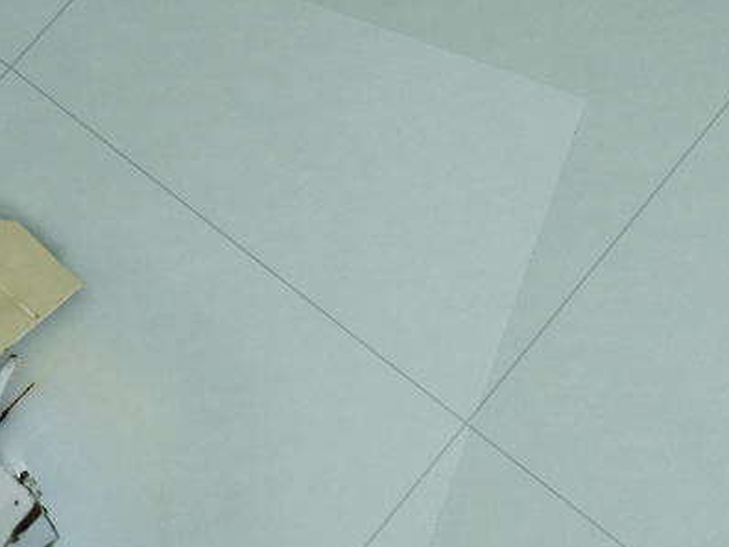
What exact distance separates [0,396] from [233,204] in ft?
1.042

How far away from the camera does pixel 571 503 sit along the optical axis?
127.24 inches

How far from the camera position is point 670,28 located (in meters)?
3.397

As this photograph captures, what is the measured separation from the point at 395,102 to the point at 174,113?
230 millimetres

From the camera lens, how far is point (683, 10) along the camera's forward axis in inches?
134.03

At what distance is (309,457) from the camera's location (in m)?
3.229

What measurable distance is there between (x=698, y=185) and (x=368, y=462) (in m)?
0.456

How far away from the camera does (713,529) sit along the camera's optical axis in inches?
127.29

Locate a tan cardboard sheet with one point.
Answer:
(2, 274)

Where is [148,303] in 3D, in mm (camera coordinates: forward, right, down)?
(3268, -219, 31)

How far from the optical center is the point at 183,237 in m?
3.292

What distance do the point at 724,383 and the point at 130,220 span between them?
626 mm

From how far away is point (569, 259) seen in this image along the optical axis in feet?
10.863

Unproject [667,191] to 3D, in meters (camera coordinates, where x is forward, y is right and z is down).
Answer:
(3.341, 0.312, -0.085)

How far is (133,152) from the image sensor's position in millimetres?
3317
